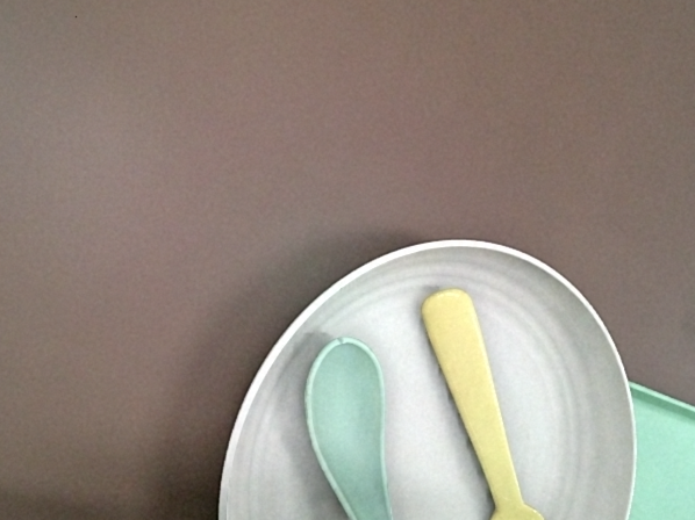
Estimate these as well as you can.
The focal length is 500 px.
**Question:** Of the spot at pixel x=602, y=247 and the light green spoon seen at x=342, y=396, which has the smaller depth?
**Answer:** The light green spoon seen at x=342, y=396.

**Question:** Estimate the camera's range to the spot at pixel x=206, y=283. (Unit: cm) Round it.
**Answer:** 19 centimeters.

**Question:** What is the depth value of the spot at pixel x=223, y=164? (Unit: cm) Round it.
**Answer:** 19 centimeters.

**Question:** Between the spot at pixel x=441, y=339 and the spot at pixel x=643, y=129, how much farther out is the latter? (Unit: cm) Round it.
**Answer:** 9 centimeters.

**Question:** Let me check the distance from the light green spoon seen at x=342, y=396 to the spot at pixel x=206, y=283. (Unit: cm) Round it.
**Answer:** 7 centimeters.

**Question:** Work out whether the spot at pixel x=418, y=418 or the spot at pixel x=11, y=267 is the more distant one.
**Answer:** The spot at pixel x=418, y=418.

